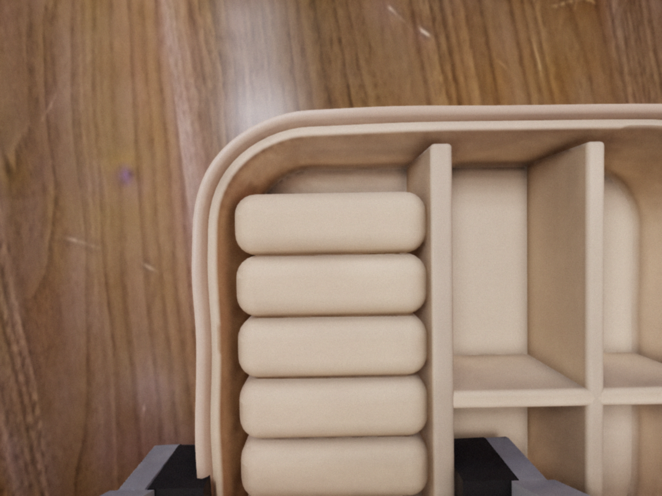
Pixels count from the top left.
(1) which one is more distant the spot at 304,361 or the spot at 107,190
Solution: spot at 107,190
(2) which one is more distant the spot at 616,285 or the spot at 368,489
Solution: spot at 616,285
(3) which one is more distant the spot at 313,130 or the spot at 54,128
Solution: spot at 54,128
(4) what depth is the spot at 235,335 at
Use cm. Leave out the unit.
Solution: 7.8
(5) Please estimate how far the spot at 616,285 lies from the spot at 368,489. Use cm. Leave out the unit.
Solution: 7.3
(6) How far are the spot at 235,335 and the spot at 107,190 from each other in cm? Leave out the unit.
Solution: 13.3
